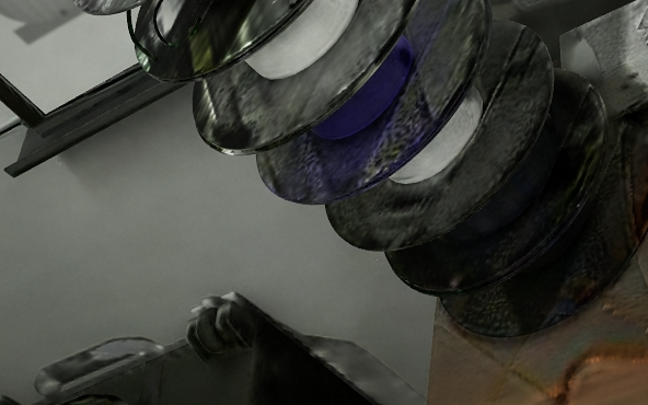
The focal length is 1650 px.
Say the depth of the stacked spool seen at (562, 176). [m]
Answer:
1.17 m
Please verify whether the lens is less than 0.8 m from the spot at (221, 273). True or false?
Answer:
false
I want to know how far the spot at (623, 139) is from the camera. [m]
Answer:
1.26 m
